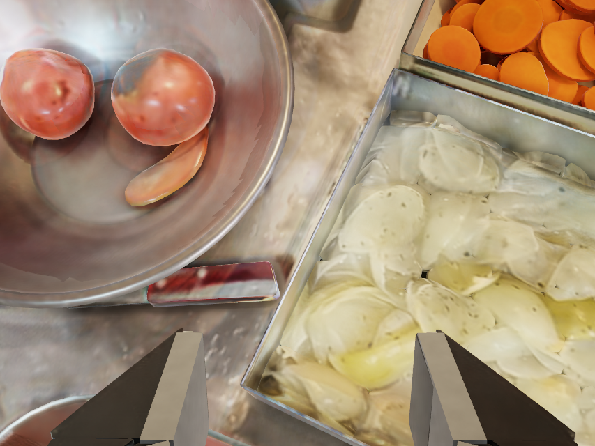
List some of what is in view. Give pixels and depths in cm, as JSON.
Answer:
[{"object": "cooked onion", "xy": [445, 313], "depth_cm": 35.7}]

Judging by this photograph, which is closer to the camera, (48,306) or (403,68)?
(48,306)

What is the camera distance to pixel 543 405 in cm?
34.3

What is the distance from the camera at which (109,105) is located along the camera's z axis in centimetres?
44.8

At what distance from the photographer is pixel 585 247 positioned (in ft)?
1.227

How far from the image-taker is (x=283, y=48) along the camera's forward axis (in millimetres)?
367

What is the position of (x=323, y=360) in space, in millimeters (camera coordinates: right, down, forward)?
(15, 78, 354)

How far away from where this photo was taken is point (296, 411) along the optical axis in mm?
315

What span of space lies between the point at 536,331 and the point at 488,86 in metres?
0.152

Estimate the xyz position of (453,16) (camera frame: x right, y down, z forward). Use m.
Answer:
(0.107, -0.143, 0.433)

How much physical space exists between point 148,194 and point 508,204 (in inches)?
9.03

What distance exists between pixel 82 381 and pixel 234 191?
0.485ft

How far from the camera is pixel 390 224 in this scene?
14.88 inches

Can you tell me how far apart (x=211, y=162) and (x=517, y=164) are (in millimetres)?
198

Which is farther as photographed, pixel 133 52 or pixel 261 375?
pixel 133 52

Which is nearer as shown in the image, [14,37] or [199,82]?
[199,82]

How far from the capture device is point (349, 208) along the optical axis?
392 millimetres

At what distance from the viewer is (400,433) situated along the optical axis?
33.3 centimetres
